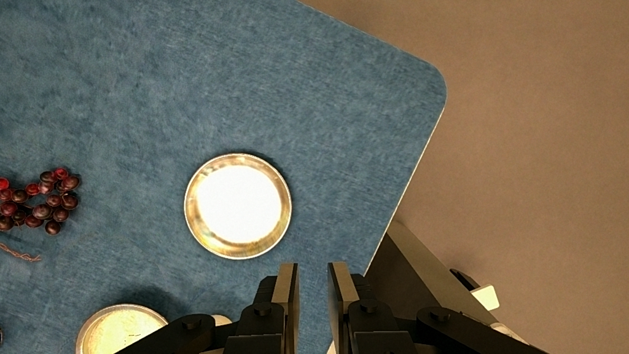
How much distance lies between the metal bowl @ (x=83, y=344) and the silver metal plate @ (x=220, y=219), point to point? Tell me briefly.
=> The metal bowl @ (x=83, y=344) and the silver metal plate @ (x=220, y=219) sit about 236 millimetres from each other.
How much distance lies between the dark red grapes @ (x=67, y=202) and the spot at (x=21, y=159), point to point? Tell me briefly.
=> The dark red grapes @ (x=67, y=202) and the spot at (x=21, y=159) sit about 86 millimetres from each other.
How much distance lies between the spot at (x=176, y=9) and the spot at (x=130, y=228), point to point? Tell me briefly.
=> The spot at (x=176, y=9) and the spot at (x=130, y=228) sit about 288 millimetres from each other.
